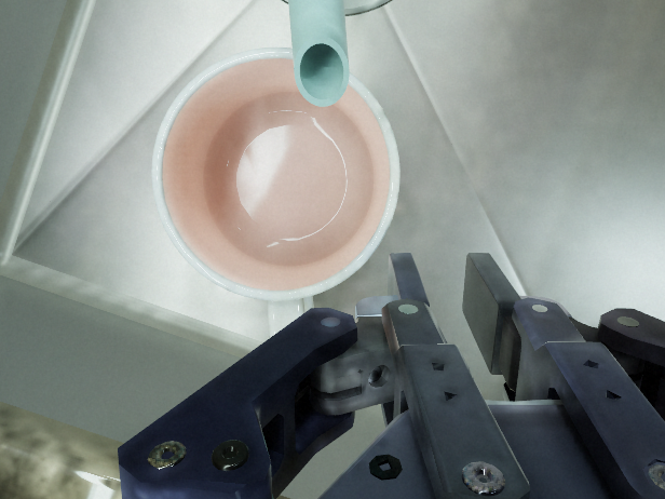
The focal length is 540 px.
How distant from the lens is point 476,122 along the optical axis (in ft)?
1.008

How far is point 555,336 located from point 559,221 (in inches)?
8.54

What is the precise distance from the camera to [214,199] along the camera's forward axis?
299mm

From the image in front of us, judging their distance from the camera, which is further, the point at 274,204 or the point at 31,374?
the point at 274,204

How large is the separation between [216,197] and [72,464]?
6.50 inches

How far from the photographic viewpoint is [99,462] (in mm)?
166

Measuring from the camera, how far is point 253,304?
31.4cm

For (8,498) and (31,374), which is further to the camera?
(31,374)

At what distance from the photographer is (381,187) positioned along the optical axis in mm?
247

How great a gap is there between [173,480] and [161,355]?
20.3 cm

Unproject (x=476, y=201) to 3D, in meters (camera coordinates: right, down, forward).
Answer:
(0.084, -0.028, 0.311)

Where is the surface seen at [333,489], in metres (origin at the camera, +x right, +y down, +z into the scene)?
(0.000, 0.035, 0.081)

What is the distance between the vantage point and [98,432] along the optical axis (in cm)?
18.9

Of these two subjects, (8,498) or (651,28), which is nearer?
(8,498)

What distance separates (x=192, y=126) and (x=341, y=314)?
0.152 meters

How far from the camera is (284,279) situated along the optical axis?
0.823 feet

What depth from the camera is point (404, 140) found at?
30.8 centimetres
